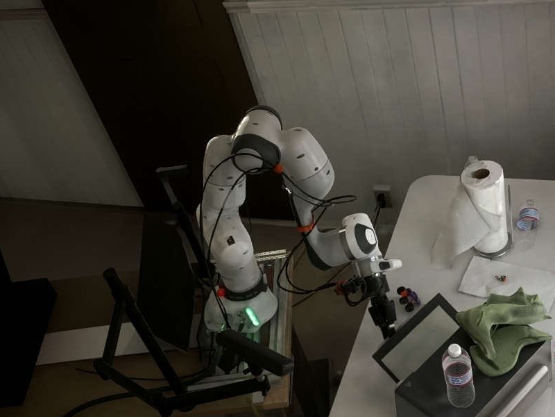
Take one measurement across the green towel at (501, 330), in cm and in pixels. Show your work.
True span ≈ 21.3 cm
Edge pixels: (469, 349), (544, 306)
Apparent span = √((544 − 469)² + (349 − 306)²) = 86 px
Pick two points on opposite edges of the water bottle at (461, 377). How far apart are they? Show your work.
True span ≈ 6.1 cm
Edge pixels: (445, 380), (472, 376)
Apparent span = √((472 − 445)² + (380 − 376)²) = 27 px
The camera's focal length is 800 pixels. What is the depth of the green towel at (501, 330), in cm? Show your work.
Depth = focal length × true span ÷ apparent span = 800 × 21.3 ÷ 86 = 198.1 cm
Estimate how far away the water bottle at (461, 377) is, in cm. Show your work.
Depth = focal length × true span ÷ apparent span = 800 × 6.1 ÷ 27 = 180.7 cm
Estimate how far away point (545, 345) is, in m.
1.980
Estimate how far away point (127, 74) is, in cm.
352.7
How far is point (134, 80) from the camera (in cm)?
353.8
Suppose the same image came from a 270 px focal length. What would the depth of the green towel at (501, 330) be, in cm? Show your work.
Depth = focal length × true span ÷ apparent span = 270 × 21.3 ÷ 86 = 66.9 cm
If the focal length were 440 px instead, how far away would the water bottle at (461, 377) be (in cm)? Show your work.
Depth = focal length × true span ÷ apparent span = 440 × 6.1 ÷ 27 = 99.4 cm
